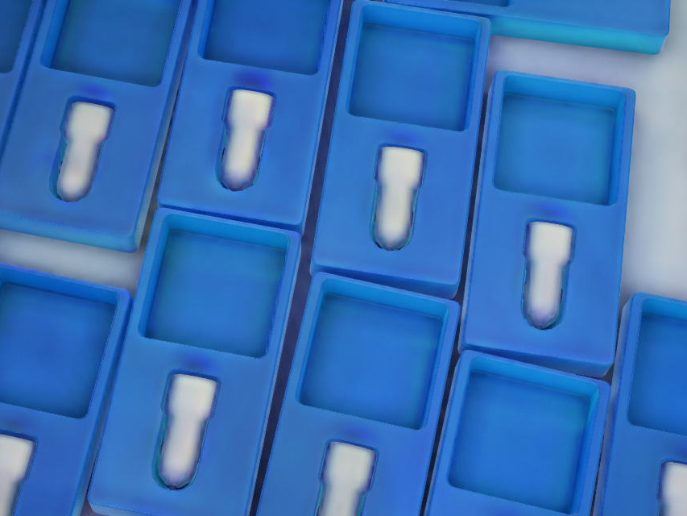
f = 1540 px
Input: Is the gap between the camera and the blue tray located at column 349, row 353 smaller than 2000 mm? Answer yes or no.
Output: Yes
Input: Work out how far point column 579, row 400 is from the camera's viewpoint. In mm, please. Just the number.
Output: 813
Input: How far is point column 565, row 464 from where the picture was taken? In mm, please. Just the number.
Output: 801
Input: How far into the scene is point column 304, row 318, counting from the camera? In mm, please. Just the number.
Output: 800
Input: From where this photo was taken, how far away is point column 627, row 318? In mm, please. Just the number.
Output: 812
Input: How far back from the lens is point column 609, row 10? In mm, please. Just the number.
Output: 872
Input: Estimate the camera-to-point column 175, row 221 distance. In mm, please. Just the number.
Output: 826
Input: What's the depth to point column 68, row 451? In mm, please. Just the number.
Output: 770
